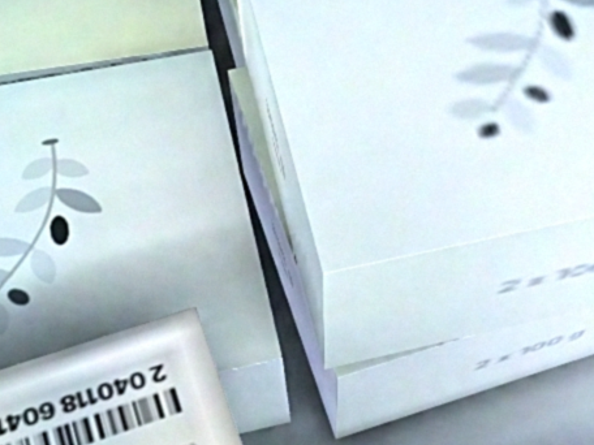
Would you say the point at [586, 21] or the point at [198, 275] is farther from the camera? the point at [198, 275]
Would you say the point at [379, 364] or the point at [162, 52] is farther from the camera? the point at [162, 52]
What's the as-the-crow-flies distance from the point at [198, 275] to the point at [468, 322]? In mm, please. Just about 62 millimeters.
